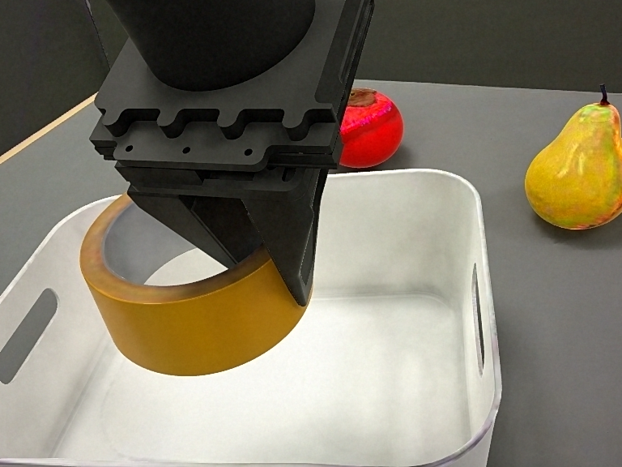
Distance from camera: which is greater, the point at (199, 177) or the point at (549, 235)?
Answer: the point at (549, 235)
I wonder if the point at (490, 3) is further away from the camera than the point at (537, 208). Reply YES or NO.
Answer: YES
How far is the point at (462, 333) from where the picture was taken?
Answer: 15.0 inches
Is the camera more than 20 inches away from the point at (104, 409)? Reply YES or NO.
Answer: NO
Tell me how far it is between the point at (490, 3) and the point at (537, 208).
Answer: 37.5 inches
